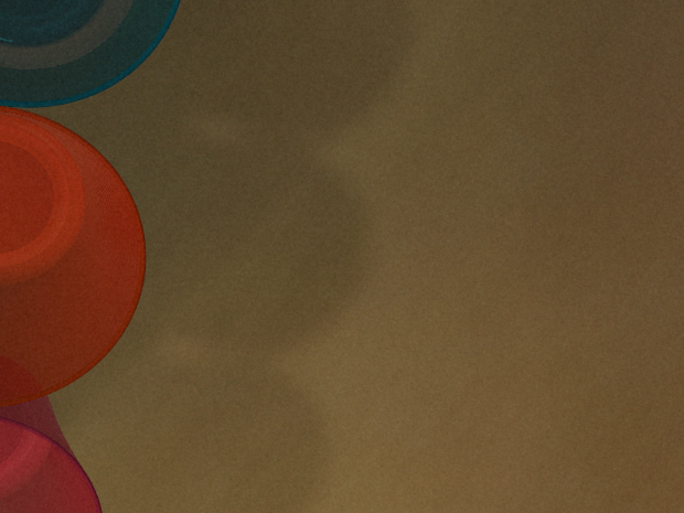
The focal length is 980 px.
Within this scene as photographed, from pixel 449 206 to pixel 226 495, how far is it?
133 millimetres

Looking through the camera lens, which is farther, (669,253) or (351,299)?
(669,253)

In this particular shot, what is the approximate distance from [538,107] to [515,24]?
0.032 metres

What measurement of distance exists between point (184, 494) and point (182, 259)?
0.087 metres

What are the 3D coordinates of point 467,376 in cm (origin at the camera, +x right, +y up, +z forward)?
(4.8, -4.7, 37.8)

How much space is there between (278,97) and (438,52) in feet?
0.195

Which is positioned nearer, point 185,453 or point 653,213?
point 185,453

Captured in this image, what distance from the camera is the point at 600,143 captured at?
37.1 cm

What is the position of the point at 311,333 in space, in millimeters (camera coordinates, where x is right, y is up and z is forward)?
(-11, -28, 353)

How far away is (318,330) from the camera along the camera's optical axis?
35.3 cm

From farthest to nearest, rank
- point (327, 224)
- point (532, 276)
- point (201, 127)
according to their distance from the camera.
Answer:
point (532, 276)
point (327, 224)
point (201, 127)

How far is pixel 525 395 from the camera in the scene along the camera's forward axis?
38.8 cm

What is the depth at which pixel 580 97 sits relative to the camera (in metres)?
0.363

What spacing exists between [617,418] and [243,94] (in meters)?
0.207

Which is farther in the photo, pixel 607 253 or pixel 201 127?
pixel 607 253

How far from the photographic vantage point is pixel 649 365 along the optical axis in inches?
15.89

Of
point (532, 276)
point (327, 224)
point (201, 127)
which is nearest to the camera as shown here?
point (201, 127)

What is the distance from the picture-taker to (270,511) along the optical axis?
36.5 cm

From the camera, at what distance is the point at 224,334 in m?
0.343

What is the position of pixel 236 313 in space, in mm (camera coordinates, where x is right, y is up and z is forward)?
(-37, -20, 342)

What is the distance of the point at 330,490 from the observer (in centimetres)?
37.1

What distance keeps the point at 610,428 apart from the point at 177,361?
185 millimetres

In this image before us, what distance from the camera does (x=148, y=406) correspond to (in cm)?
34.1
